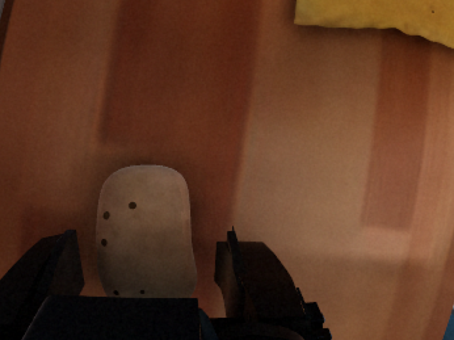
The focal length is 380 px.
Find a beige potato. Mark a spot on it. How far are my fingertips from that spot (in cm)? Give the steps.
Where the fingertips would meet: pixel (151, 262), depth: about 13.1 cm
Beige potato: pixel (135, 246), depth: about 12.4 cm
Forward = object depth - fingertip depth = 12.4 - 13.1 = -0.7 cm
Right of the fingertips: about -0.5 cm
Down from the fingertips: about -0.7 cm
Straight-line distance = sqrt(forward^2 + right^2 + down^2) = sqrt((-0.7)^2 + (-0.5)^2 + (-0.7)^2) = 1.1 cm
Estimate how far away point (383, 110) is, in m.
0.156
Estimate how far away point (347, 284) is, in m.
0.163
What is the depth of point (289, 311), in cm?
8.5
